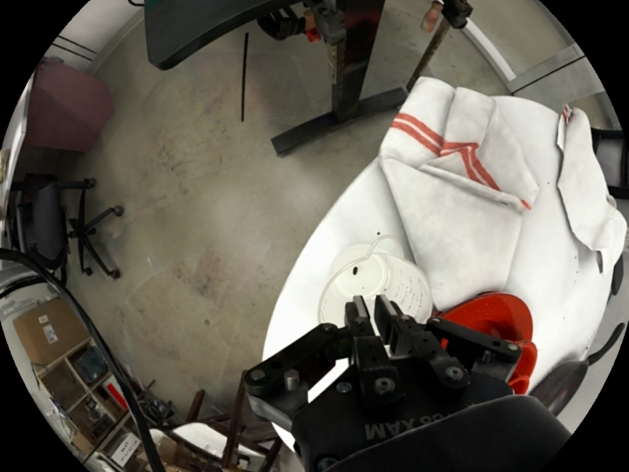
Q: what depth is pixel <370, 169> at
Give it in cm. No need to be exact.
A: 21 cm
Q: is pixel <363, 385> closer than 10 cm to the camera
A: Yes
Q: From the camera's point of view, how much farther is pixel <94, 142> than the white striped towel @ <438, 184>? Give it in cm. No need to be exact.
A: 77 cm
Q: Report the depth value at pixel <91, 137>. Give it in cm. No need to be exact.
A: 91 cm
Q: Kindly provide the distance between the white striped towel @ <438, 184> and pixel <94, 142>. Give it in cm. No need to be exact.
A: 198 cm
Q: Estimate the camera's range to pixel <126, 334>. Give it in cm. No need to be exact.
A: 115 cm
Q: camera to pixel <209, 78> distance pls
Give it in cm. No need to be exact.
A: 88 cm
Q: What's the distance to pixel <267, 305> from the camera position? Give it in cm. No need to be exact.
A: 103 cm
